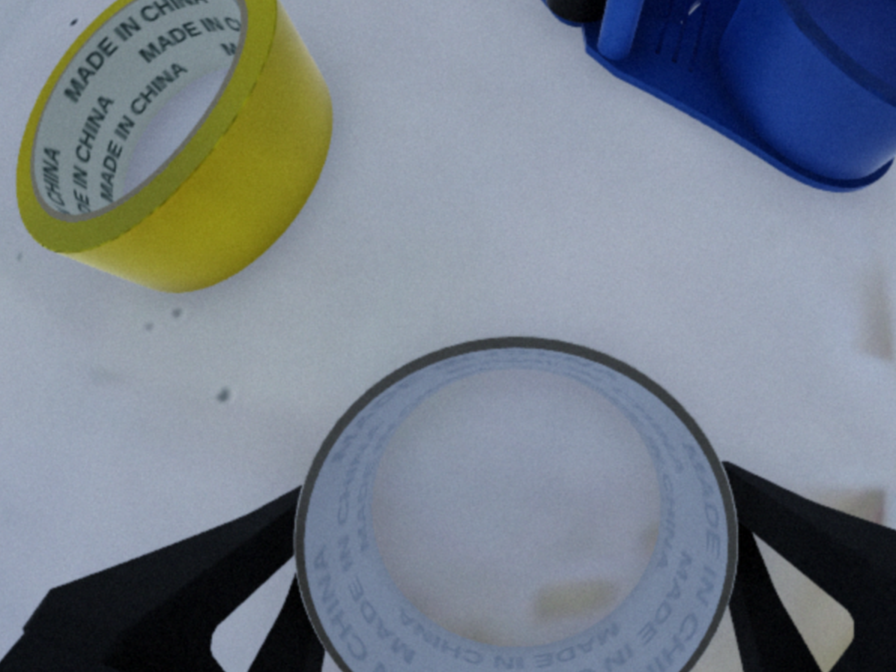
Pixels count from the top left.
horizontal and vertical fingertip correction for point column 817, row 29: Right 7 centimeters / up 11 centimeters
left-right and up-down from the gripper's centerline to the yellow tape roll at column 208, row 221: Left 8 centimeters / up 6 centimeters
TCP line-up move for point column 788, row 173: Right 8 centimeters / up 7 centimeters
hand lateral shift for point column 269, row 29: Left 6 centimeters
